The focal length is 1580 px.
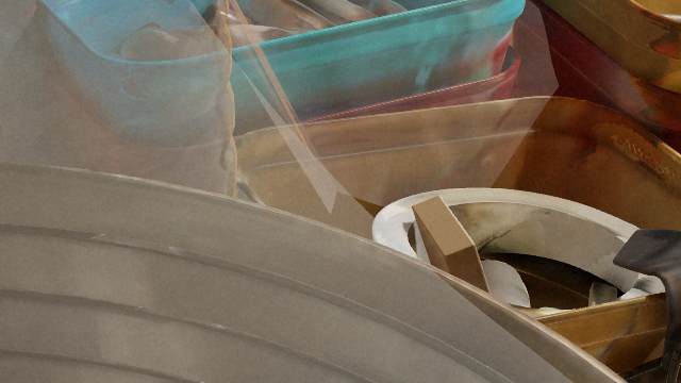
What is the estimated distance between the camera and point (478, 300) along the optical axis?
0.957 ft

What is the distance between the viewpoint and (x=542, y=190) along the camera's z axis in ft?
2.316

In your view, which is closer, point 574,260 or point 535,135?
point 574,260

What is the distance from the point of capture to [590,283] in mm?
661

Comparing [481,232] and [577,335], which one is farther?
[481,232]

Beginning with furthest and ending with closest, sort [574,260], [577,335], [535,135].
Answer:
[535,135] → [574,260] → [577,335]

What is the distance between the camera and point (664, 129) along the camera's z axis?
686 millimetres

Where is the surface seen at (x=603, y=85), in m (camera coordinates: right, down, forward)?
(0.117, -0.047, 0.702)

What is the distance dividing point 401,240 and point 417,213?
13 millimetres

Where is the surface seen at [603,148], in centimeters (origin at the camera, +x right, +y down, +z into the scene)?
(11.6, -1.9, 69.5)

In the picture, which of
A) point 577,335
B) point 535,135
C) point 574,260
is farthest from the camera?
point 535,135

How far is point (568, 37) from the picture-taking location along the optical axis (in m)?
0.725

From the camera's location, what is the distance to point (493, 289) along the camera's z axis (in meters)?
0.634

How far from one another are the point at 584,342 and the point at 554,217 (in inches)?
4.21

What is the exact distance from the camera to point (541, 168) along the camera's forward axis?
0.703 metres

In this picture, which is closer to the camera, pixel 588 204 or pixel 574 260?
pixel 574 260

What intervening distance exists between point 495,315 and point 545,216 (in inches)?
14.45

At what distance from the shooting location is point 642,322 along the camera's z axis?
561 millimetres

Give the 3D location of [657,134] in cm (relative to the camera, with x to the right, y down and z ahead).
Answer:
(13.8, -2.5, 68.9)

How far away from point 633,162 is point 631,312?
0.141 metres

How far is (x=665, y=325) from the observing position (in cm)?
56.9

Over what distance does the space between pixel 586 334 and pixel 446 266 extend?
68mm

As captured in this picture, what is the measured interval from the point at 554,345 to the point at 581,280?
39.0 cm
